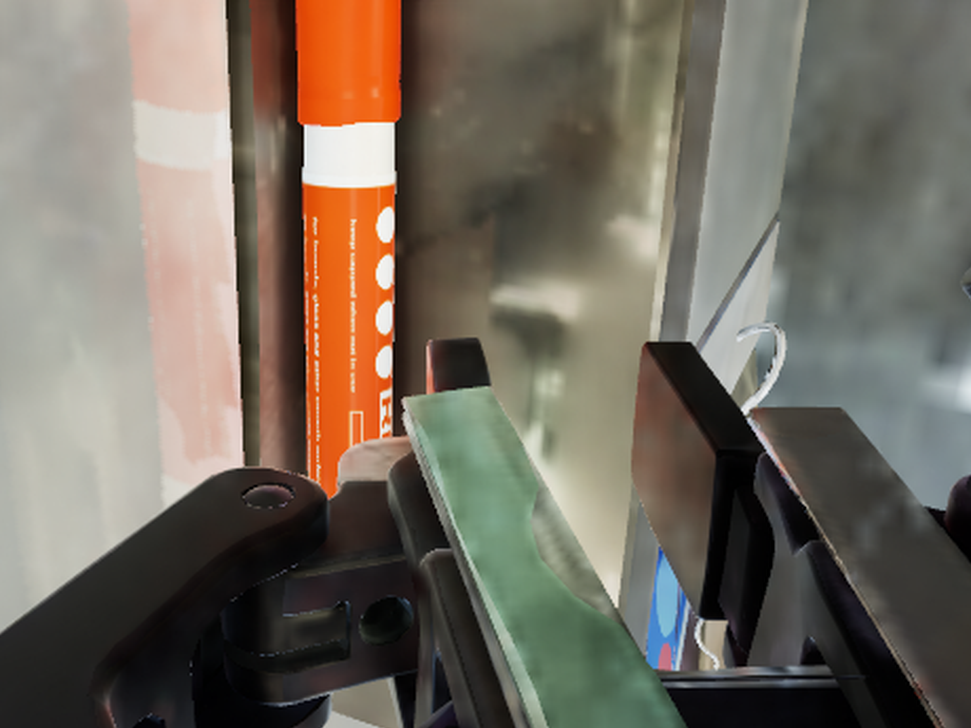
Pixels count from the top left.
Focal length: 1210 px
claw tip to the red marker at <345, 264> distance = 57 millimeters
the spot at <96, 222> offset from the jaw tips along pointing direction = 18 millimeters
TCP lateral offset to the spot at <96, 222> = left 66 millimeters
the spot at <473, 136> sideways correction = left 8 millimeters
